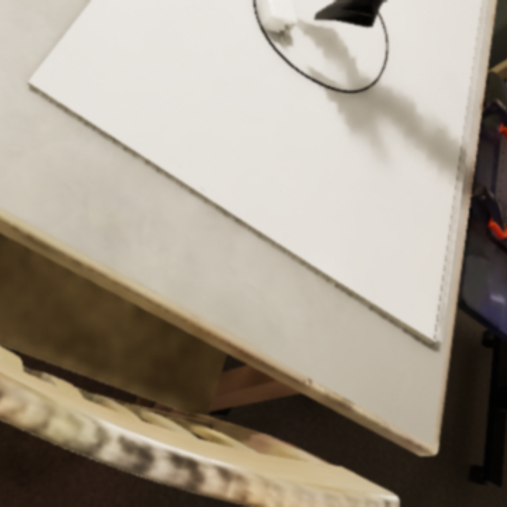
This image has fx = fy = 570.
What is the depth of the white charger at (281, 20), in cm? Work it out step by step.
Actual size ≈ 4.9 cm
Opposite edges: (261, 20), (297, 20)
Size in pixels = 297 − 261 = 36 px
Depth = focal length × actual size / size in pixels = 570 × 4.9 / 36 = 77.6 cm
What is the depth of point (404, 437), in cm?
72.2
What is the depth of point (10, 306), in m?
0.765
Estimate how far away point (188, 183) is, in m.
0.627
